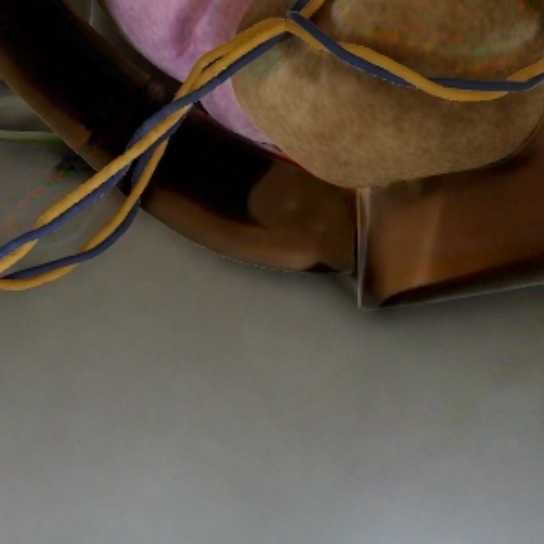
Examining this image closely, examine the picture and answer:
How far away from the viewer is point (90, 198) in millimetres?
428

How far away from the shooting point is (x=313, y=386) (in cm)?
46.9

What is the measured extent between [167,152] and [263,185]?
4.1 cm

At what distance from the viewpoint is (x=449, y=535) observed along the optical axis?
1.538 feet

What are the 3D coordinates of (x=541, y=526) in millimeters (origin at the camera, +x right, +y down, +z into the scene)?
(99, 93, 470)

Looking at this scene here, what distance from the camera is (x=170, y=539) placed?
46.4 cm

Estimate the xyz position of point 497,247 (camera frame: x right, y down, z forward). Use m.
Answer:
(0.082, -0.009, 0.459)

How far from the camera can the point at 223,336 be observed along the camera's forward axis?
0.471 meters

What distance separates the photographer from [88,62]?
0.516 m

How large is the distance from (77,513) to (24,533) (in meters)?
0.020

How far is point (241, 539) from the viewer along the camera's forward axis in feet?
1.528

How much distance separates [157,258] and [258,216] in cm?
4.2

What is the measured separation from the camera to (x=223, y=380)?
1.533ft

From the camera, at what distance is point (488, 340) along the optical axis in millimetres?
478

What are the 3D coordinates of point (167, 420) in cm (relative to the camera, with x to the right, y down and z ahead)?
(-3.8, 5.4, 46.3)
